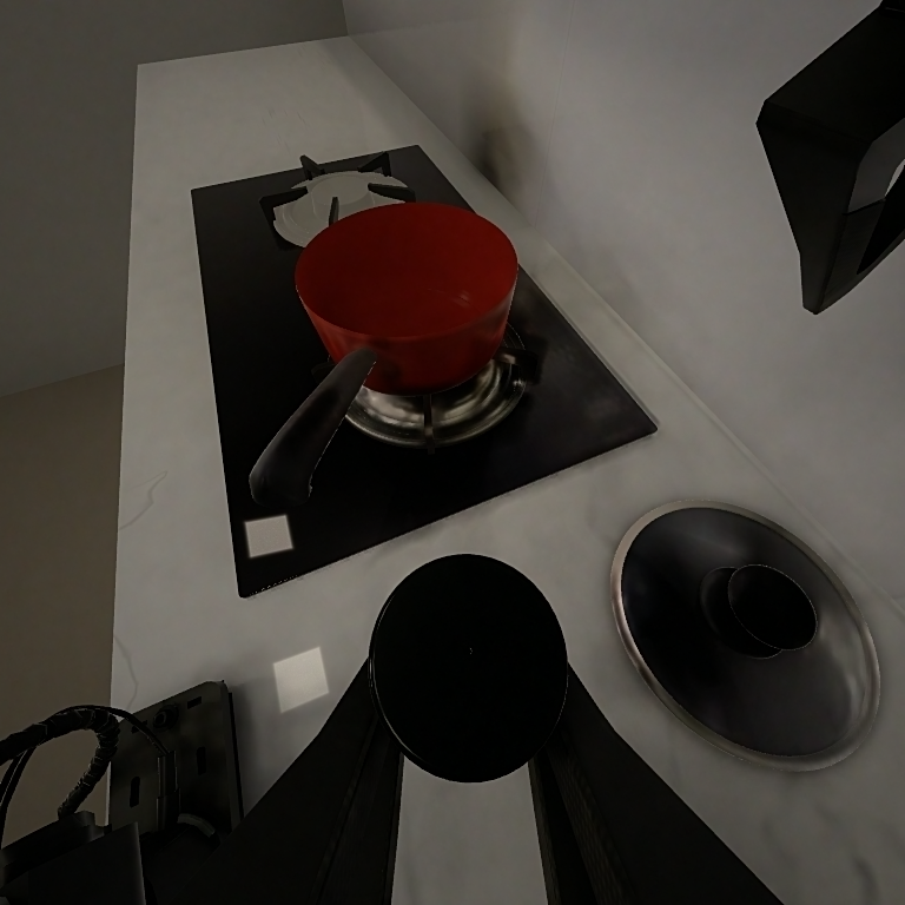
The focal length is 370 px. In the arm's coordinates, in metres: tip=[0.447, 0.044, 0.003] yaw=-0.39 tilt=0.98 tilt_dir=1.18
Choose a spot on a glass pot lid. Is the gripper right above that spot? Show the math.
Glass pot lid: pixel (761, 659)
Where the gripper would land: (461, 651)
Gap right in the image ≈ 0.217 m
Gap up in the image ≈ -0.003 m
Image right, in the arm's axes = (cos(yaw), sin(yaw)) = (cos(-0.39), sin(-0.39)) = (0.925, -0.380)
Image up, in the arm's axes = (-sin(yaw), cos(yaw)) = (0.380, 0.925)
Move = gap right * image right + gap up * image up = 0.217 * (0.925, -0.380) + (-0.003) * (0.380, 0.925) = (0.200, -0.085) m
New position = tip + move = (0.447, 0.044) + (0.200, -0.085) = (0.647, -0.041) m
Length of the move = sqrt(0.200^2 + (-0.085)^2) = 0.217 m
Lined up (within 0.02 m)? 0.217 >= 0.02, so no
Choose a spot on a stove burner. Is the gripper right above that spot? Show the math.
Stove burner: pixel (524, 358)
Where the gripper would land: (461, 651)
Gap right in the image ≈ 0.073 m
Gap up in the image ≈ 0.273 m
Image right, in the arm's axes = (cos(yaw), sin(yaw)) = (cos(-0.39), sin(-0.39)) = (0.925, -0.380)
Image up, in the arm's axes = (-sin(yaw), cos(yaw)) = (0.380, 0.925)
Move = gap right * image right + gap up * image up = 0.073 * (0.925, -0.380) + 0.273 * (0.380, 0.925) = (0.171, 0.225) m
New position = tip + move = (0.447, 0.044) + (0.171, 0.225) = (0.618, 0.269) m
Length of the move = sqrt(0.171^2 + 0.225^2) = 0.283 m
Lined up (within 0.02 m)? 0.283 >= 0.02, so no
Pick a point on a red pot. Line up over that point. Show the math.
Red pot: pixel (383, 306)
Where the gripper would land: (461, 651)
Gap right in the image ≈ -0.080 m
Gap up in the image ≈ 0.347 m
Image right, in the arm's axes = (cos(yaw), sin(yaw)) = (cos(-0.39), sin(-0.39)) = (0.925, -0.380)
Image up, in the arm's axes = (-sin(yaw), cos(yaw)) = (0.380, 0.925)
Move = gap right * image right + gap up * image up = -0.080 * (0.925, -0.380) + 0.347 * (0.380, 0.925) = (0.058, 0.351) m
New position = tip + move = (0.447, 0.044) + (0.058, 0.351) = (0.505, 0.395) m
Length of the move = sqrt(0.058^2 + 0.351^2) = 0.356 m
Lined up before moving (within 0.02 m)? 0.356 >= 0.02, so no
